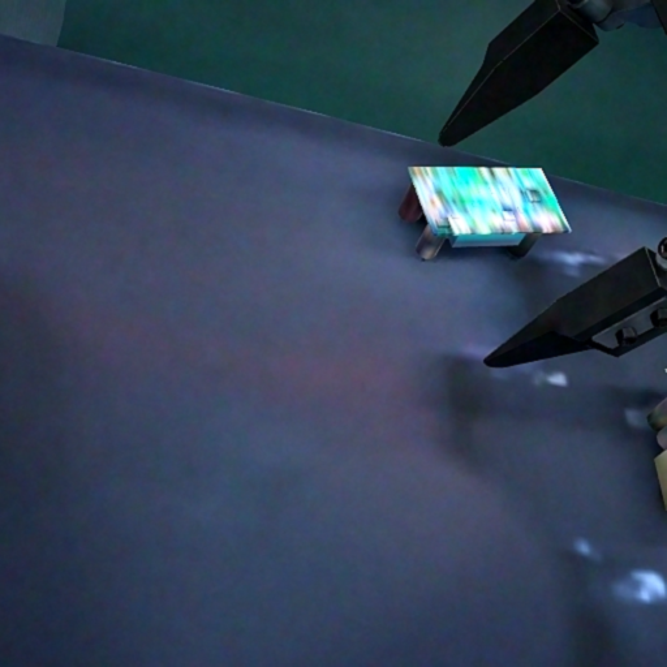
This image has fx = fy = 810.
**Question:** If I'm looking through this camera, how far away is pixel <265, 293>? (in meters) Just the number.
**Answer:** 0.293

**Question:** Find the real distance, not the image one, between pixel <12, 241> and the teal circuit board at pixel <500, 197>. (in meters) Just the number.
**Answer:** 0.182

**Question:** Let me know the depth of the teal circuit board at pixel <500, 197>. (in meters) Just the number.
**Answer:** 0.317

